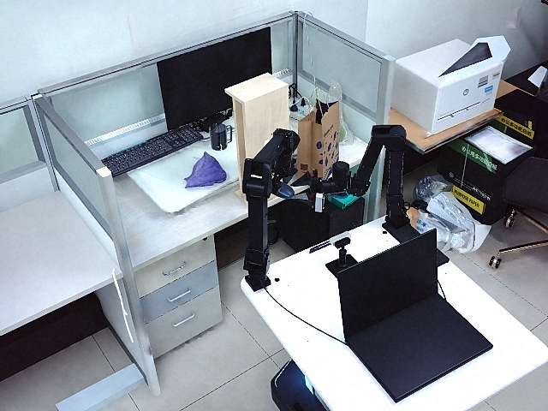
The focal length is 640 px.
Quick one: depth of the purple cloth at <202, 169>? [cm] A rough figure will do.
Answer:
About 261 centimeters.
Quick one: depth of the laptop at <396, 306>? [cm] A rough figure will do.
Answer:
About 206 centimeters.
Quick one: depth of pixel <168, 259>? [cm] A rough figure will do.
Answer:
About 258 centimeters.
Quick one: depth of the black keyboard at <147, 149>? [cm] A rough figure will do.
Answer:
About 274 centimeters.
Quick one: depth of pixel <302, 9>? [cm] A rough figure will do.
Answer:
About 302 centimeters.
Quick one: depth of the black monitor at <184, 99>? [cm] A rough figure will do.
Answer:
About 271 centimeters.
